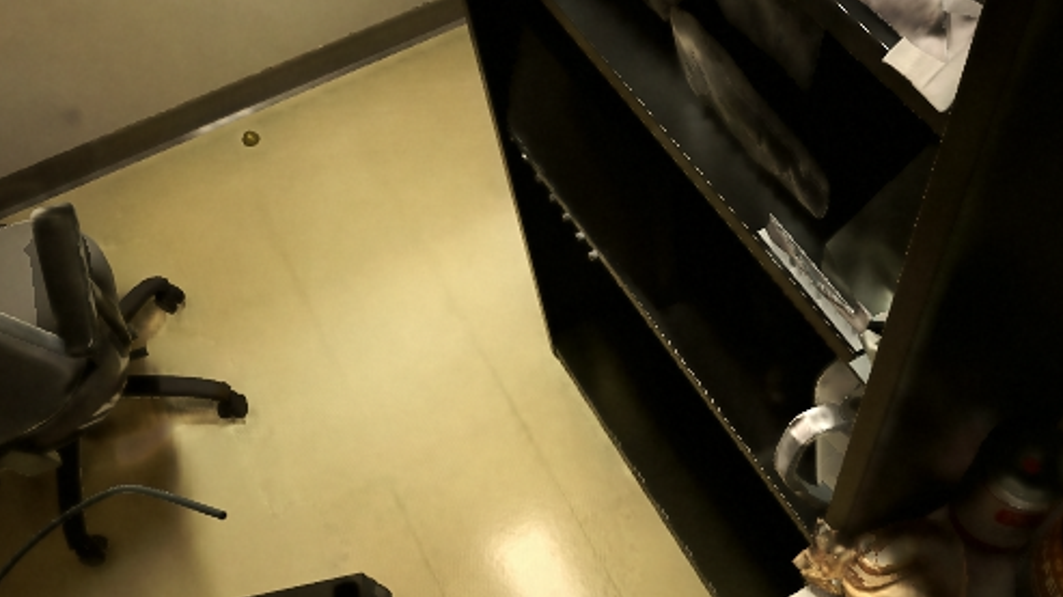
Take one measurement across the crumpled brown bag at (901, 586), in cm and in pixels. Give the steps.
Actual size ≈ 14.9 cm
Endpoints: (812, 586), (965, 586)
Size in the image = 965 - 812 = 153 px
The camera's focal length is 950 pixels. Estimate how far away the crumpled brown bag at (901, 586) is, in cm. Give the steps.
Depth = focal length × actual size / size in the image = 950 × 14.9 / 153 = 92.5 cm
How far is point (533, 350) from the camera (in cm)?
216.6
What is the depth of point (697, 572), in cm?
185.8
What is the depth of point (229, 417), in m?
2.107
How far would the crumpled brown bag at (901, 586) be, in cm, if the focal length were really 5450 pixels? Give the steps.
Depth = focal length × actual size / size in the image = 5450 × 14.9 / 153 = 530.8 cm
